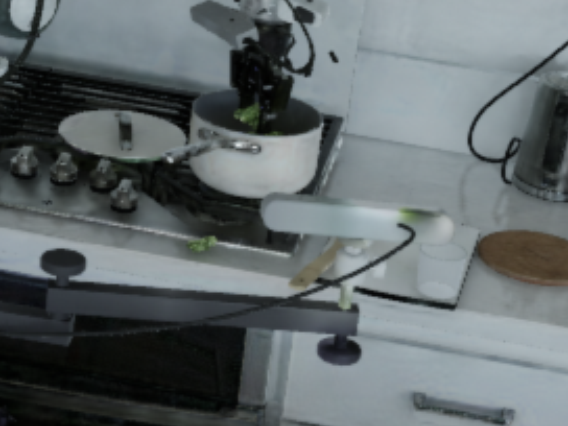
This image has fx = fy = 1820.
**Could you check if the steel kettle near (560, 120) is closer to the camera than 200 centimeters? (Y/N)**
N

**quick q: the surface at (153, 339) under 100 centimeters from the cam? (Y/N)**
N

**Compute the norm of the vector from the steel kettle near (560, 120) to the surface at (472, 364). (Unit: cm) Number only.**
48

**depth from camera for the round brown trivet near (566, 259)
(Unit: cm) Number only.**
277

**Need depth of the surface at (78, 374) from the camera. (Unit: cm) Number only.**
274

